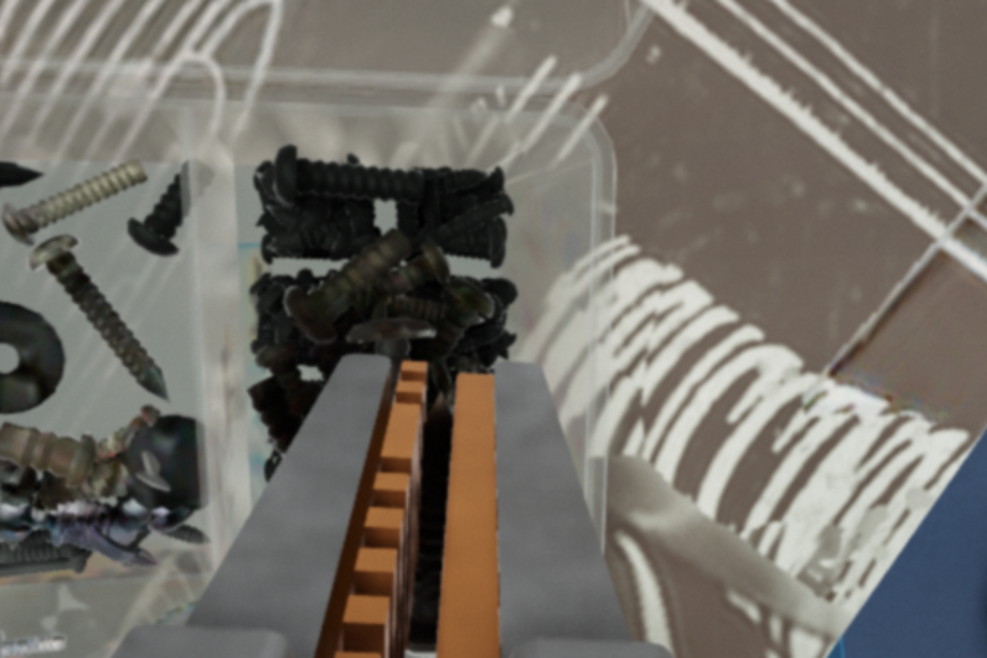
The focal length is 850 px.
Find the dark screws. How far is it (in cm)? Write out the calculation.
Pixel: (446, 209)
Endpoints: (454, 171), (454, 254)
Apparent span = 254 − 171 = 83 px
Physical span ≈ 1.0 cm
Depth = focal length × physical span / apparent span = 850 × 1.0 / 83 = 10.2 cm
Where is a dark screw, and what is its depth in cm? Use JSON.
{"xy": [92, 310], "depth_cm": 10.9}
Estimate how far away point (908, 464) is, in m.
0.145
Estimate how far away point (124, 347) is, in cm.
11.1
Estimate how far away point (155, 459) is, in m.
0.111
